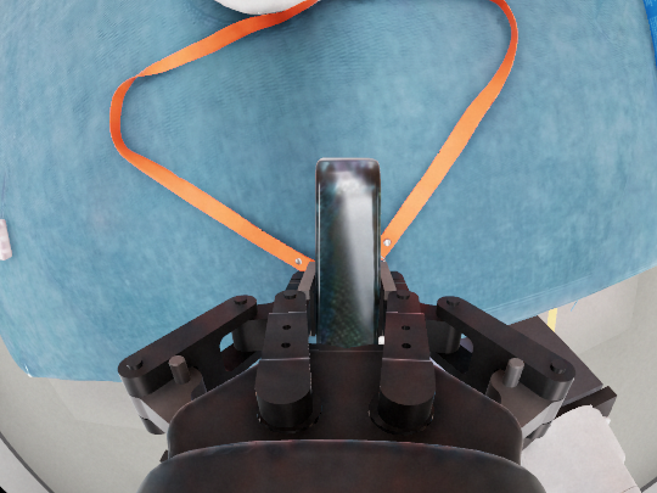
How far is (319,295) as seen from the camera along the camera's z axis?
12.7cm

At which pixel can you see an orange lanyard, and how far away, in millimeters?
(172, 179), 244 millimeters

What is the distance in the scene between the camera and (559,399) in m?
0.063

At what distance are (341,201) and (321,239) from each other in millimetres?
17

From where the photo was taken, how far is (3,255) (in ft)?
0.888

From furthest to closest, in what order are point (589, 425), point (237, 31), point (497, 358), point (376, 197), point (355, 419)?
point (589, 425), point (237, 31), point (376, 197), point (497, 358), point (355, 419)

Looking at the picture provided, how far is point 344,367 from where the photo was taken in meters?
0.079

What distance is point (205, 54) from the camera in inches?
8.40

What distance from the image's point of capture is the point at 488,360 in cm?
8.5

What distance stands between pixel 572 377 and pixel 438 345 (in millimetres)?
54

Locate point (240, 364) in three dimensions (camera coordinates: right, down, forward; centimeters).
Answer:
(-3.3, 4.4, 10.7)

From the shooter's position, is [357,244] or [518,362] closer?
[518,362]

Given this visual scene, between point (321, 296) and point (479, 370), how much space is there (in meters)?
0.067

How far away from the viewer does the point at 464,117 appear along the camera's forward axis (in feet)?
0.701

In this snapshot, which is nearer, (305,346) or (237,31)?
(305,346)

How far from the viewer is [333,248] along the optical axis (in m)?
0.124

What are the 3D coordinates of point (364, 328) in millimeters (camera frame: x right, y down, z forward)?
(15, 34, 128)

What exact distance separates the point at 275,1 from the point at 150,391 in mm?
256
